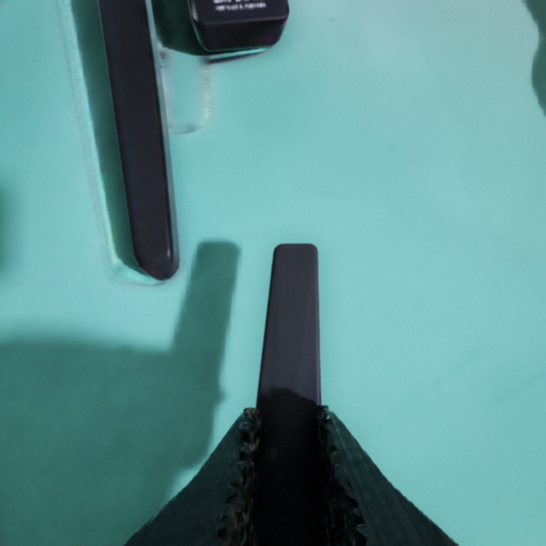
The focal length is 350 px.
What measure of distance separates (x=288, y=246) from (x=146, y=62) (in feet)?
0.347

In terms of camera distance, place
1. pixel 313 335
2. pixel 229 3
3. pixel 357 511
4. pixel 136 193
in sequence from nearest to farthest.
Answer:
pixel 357 511
pixel 313 335
pixel 136 193
pixel 229 3

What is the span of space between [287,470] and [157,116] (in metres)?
0.138

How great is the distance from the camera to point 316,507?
8.8 cm

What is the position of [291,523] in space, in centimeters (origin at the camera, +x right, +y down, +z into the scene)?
(0.4, 6.2, 8.7)

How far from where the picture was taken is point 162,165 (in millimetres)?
141

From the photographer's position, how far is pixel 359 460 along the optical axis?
0.221 ft

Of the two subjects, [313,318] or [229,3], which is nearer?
[313,318]

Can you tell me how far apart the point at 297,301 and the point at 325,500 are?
2.02 inches

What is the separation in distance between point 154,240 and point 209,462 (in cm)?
8.9

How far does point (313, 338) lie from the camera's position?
0.340 feet

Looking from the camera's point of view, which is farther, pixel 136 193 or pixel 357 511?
pixel 136 193

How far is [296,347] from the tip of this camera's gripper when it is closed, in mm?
22

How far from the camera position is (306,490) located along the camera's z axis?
90 mm

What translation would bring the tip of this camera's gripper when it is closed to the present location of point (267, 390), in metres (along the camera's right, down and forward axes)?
(-0.006, -0.009, 0.002)

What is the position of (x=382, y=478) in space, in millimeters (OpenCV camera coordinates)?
(19, 36, 61)

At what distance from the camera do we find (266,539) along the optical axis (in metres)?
0.086

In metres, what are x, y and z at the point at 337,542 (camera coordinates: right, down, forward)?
(0.011, 0.047, 0.062)

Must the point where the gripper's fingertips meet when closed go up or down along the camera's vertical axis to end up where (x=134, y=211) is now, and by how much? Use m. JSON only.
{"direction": "up", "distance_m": 0.066}

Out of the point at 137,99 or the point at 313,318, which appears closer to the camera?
the point at 313,318

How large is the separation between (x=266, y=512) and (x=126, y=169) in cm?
12.7

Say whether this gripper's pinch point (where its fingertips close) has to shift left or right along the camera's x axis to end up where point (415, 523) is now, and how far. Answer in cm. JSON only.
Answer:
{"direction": "right", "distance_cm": 1.6}

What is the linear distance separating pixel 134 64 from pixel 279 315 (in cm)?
12.5

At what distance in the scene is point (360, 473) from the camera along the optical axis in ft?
0.206

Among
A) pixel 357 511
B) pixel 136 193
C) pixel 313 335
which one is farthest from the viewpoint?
pixel 136 193

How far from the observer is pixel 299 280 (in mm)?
110

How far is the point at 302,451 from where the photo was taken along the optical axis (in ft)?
0.305
